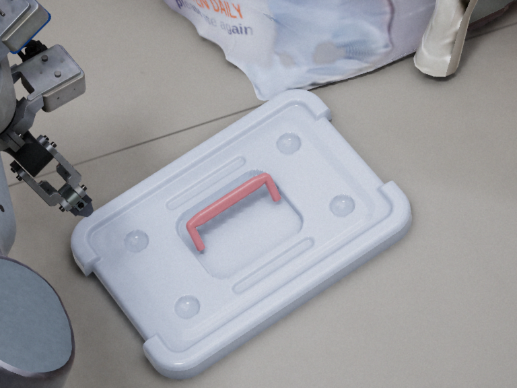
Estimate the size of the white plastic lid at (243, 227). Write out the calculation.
Physical span ≈ 26.8 cm
Opposite edges: (121, 309), (356, 152)
Span in pixels = √((356 - 121)² + (309 - 152)²) = 283 px
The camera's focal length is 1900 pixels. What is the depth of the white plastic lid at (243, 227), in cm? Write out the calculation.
Depth = focal length · physical span / span in pixels = 1900 · 26.8 / 283 = 179.9 cm
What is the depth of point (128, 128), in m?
1.860
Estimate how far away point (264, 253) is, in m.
1.756
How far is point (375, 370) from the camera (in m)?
1.697
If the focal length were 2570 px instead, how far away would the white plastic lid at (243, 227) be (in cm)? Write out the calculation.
Depth = focal length · physical span / span in pixels = 2570 · 26.8 / 283 = 243.4 cm
